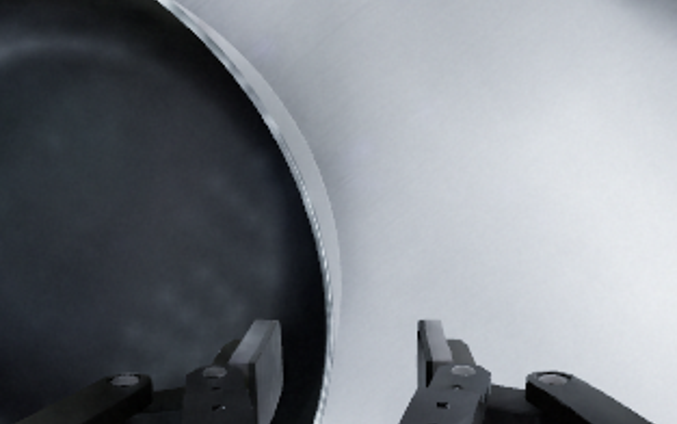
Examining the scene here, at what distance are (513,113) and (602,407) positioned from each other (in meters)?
0.195

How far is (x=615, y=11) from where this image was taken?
0.944 feet

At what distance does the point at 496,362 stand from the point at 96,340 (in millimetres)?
190

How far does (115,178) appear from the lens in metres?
0.307

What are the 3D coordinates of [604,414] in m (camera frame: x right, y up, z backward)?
(0.049, -0.037, -0.117)

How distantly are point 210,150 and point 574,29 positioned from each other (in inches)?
6.61

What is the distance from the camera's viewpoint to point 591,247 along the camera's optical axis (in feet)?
0.985

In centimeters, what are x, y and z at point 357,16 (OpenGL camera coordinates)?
(0.9, 8.4, -29.5)

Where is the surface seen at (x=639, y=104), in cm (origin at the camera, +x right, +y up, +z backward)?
(13.4, 4.7, -29.2)

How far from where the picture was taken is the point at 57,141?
306 millimetres

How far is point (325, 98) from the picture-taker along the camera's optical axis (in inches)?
11.79

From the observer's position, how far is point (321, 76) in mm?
298

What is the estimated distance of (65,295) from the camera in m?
0.315

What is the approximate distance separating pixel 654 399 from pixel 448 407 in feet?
0.795

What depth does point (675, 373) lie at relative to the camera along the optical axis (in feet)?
1.000

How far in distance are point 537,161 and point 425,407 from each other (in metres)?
0.206

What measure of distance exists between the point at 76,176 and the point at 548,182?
8.36 inches

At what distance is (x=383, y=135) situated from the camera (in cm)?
30.0
